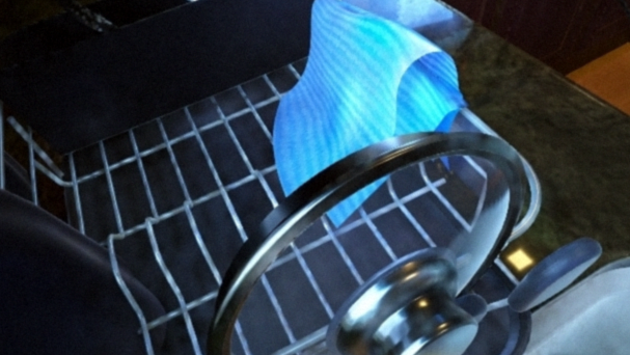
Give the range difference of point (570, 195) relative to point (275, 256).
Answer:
25.1 cm
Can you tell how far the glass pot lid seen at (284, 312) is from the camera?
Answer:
14.3 cm
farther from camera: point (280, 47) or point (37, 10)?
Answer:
Point (37, 10)
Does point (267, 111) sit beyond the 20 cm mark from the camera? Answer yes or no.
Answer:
Yes
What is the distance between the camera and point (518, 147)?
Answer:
42.2 cm
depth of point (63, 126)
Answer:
39.1 cm
